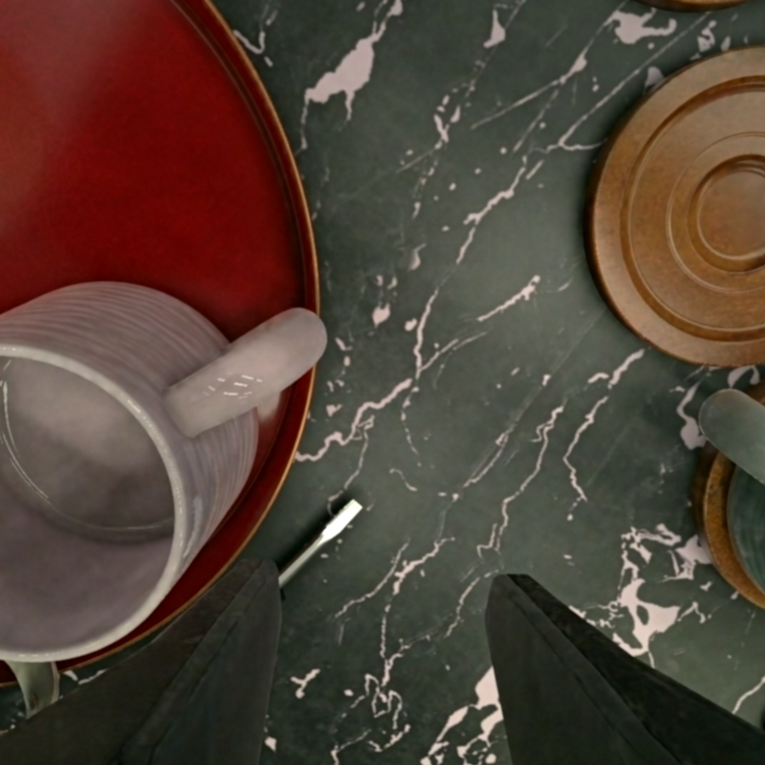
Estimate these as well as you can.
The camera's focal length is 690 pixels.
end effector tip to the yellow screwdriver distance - 6 inches.
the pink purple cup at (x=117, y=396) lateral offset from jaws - Left by 3 inches.
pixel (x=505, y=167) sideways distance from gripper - Right by 2 inches.
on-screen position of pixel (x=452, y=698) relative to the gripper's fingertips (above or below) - Below.
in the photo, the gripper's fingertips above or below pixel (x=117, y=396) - Below.
